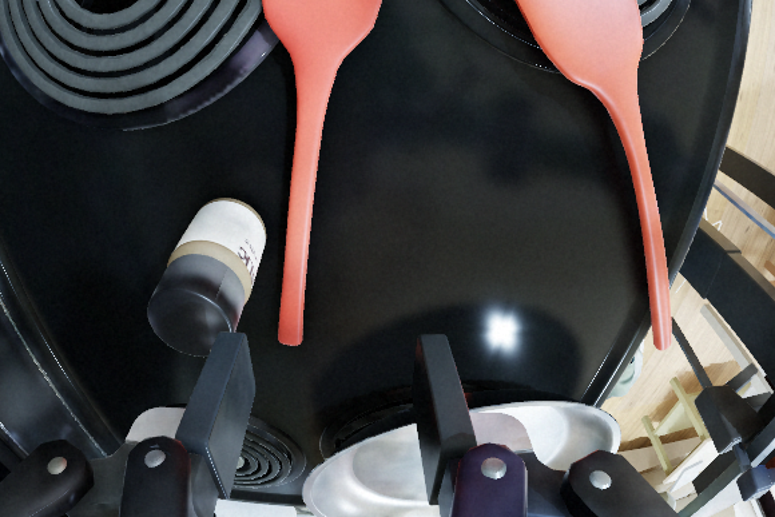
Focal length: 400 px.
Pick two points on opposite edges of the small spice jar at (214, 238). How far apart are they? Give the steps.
Physical size ~ 4.2 cm
Opposite edges: (188, 226), (260, 260)
Apparent size = sqrt((260 - 188)**2 + (260 - 226)**2) = 80 px
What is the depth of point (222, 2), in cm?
15.3
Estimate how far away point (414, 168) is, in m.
0.213
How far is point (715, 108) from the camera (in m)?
0.172
